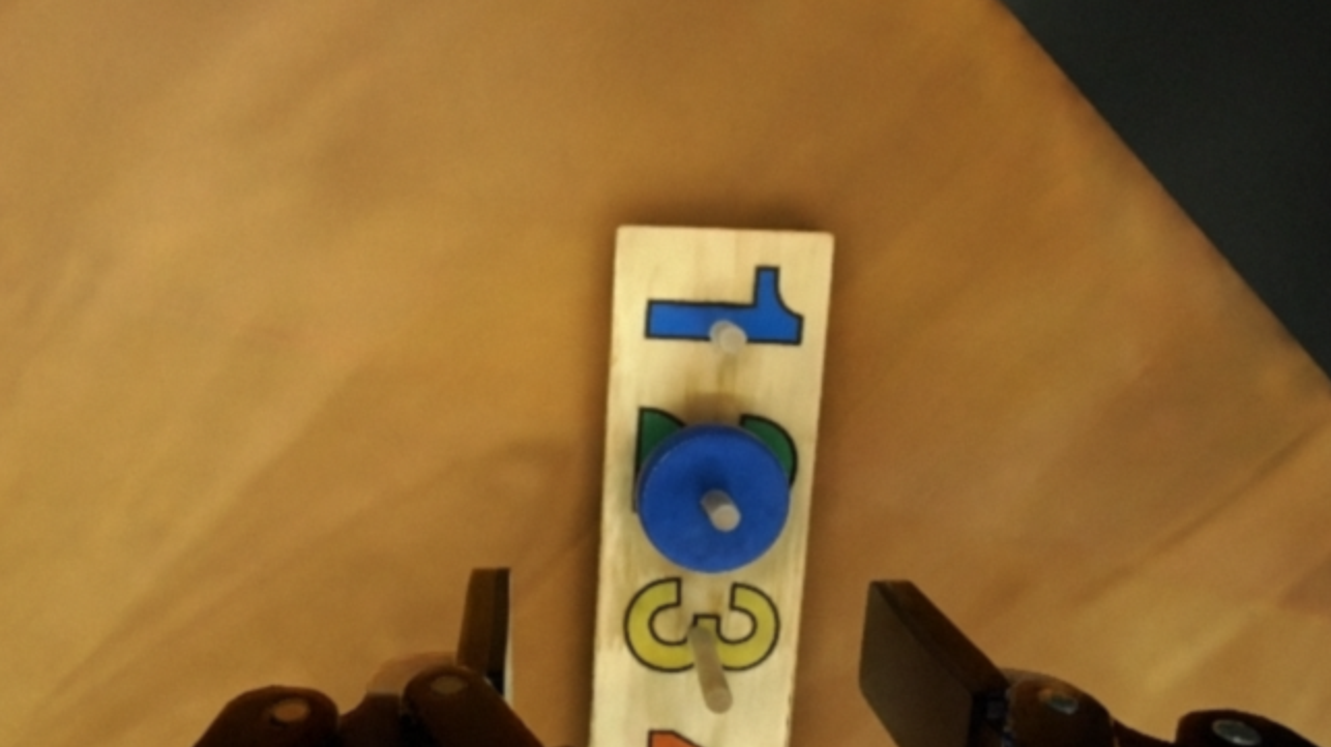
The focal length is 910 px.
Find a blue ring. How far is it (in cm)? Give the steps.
Position in the image: (686, 476)
Edges: (658, 444), (765, 551)
Apparent size = √((765 − 658)² + (551 − 444)²) = 151 px
True size ≈ 3.8 cm
Distance from the camera = focal length × true size ÷ apparent size = 910 × 3.8 ÷ 151 = 22.9 cm
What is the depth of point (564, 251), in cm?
23.6
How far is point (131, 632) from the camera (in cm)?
25.4
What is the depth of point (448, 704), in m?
0.109
